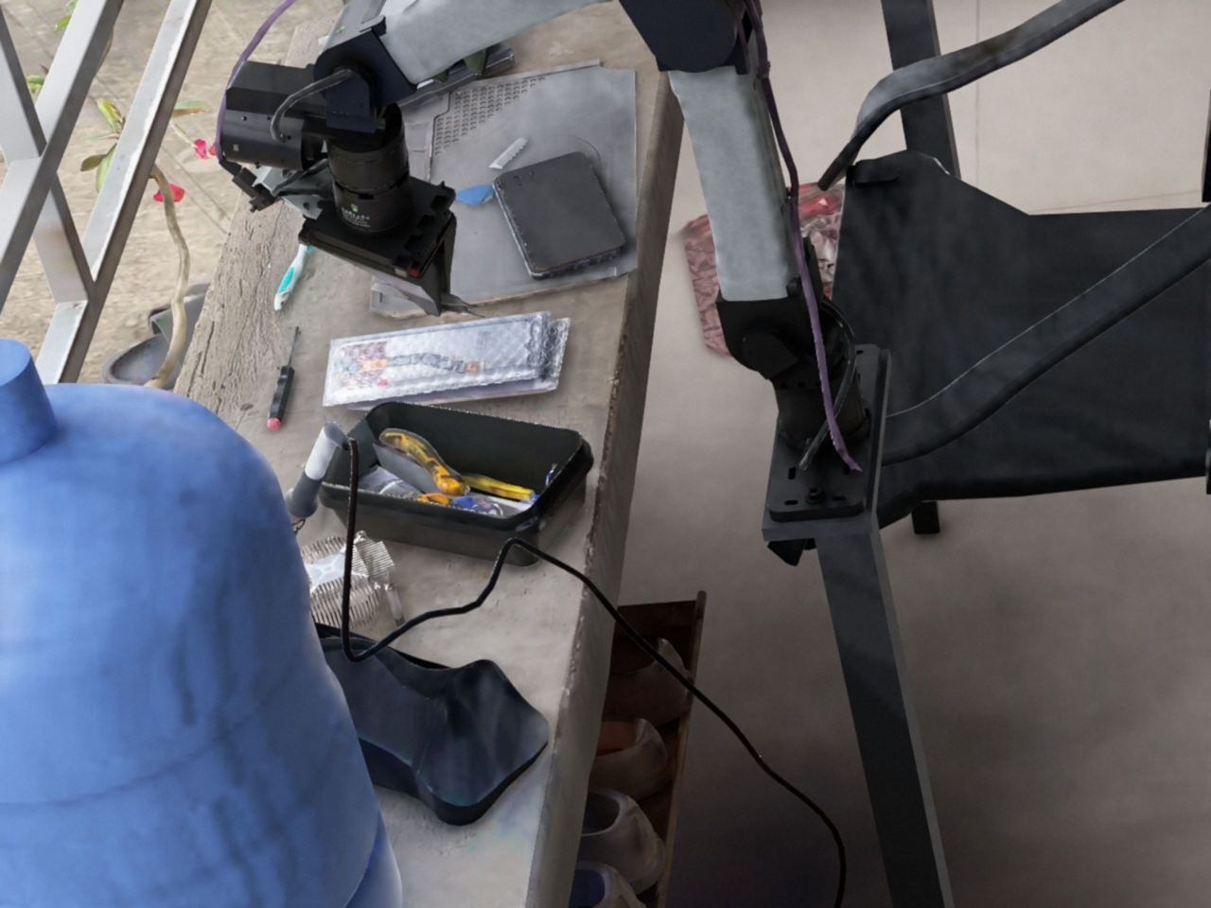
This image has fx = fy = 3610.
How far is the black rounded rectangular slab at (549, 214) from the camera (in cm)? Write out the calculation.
Real size ≈ 7.7 cm
Opposite edges: (519, 227), (602, 192)
Size in the image = sqrt((602 - 519)^2 + (227 - 192)^2) = 90 px
Distance from the camera = focal length * real size / size in the image = 3610 * 7.7 / 90 = 308.9 cm
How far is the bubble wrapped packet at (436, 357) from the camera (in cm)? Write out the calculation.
Real size ≈ 17.5 cm
Opposite edges: (326, 373), (543, 343)
Size in the image = sqrt((543 - 326)^2 + (373 - 343)^2) = 219 px
Distance from the camera = focal length * real size / size in the image = 3610 * 17.5 / 219 = 288.5 cm
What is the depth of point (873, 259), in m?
3.17
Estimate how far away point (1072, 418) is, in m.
2.98
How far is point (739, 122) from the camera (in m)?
2.49
